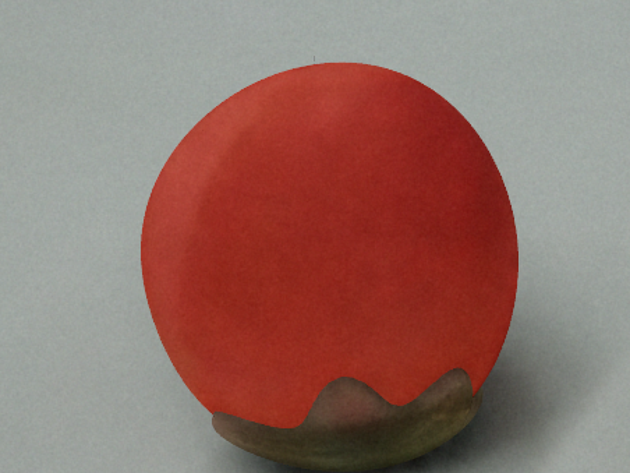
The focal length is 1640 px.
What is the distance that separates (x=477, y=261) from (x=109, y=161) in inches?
4.98

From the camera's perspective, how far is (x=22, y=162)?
1.088 feet

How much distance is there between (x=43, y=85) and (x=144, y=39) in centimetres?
2.8

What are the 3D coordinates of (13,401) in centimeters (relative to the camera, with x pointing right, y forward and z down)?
(-4.7, 25.9, 2.6)

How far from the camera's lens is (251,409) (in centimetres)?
21.6

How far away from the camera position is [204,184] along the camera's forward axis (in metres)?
0.211

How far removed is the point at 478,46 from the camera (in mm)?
351

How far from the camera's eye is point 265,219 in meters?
0.207

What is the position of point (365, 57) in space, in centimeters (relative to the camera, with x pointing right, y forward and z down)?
(1.1, 35.4, -3.8)

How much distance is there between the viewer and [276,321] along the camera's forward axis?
0.683 feet

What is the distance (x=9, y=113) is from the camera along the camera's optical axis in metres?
0.353

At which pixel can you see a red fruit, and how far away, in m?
(385, 261), 0.209 m

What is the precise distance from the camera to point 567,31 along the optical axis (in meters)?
0.352
